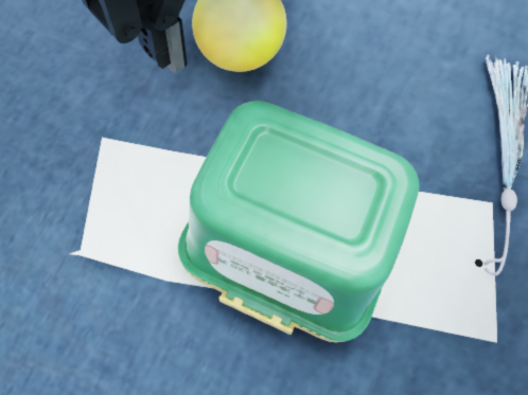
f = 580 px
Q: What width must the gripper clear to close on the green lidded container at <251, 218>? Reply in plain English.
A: About 3.0 in, judging by the image.
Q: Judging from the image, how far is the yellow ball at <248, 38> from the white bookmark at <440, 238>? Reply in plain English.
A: approx 5.4 in
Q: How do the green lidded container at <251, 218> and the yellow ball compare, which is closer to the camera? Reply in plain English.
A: The green lidded container is closest.
